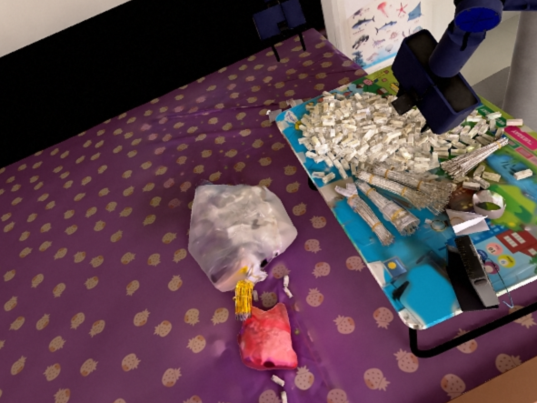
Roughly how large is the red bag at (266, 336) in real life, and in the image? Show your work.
Physical size ≈ 11.8 cm
Edge pixels: (237, 339), (290, 335)
Size in pixels = √((290 − 237)² + (339 − 335)²) = 53 px
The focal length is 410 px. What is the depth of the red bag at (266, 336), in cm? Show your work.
Depth = focal length × physical size / size in pixels = 410 × 11.8 / 53 = 91.3 cm
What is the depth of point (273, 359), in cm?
85.3
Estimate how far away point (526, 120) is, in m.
1.29
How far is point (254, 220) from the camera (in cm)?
106.7
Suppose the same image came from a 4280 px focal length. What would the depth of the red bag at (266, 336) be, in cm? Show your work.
Depth = focal length × physical size / size in pixels = 4280 × 11.8 / 53 = 952.9 cm
